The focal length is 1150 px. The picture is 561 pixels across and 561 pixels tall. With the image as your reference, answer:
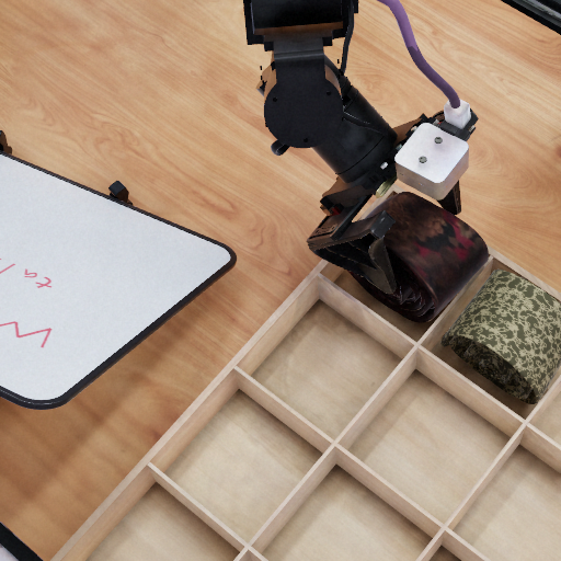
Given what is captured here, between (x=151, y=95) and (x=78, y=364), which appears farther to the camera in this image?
(x=151, y=95)

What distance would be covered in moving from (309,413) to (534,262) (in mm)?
250

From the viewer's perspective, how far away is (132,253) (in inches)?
39.09

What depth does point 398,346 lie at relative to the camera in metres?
0.994

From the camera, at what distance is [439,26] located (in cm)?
117.4

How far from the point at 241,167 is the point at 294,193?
60 millimetres

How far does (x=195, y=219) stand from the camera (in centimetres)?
109.2

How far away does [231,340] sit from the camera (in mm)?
1033

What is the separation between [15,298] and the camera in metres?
0.900

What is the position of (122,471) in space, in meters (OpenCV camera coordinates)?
(-0.135, 0.163, 0.985)

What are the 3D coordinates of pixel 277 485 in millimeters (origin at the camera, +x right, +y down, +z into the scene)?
(-2, 172, 967)

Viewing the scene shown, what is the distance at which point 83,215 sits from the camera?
3.392 ft

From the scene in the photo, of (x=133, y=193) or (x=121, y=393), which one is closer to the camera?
(x=121, y=393)

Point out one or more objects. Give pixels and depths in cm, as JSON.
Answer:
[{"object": "green patterned rolled tie", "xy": [519, 333], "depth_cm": 91.9}]

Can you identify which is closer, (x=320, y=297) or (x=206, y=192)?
(x=320, y=297)

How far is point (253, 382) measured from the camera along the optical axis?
959 millimetres

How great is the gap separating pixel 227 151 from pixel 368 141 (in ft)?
0.868

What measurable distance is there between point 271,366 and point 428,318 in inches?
5.68
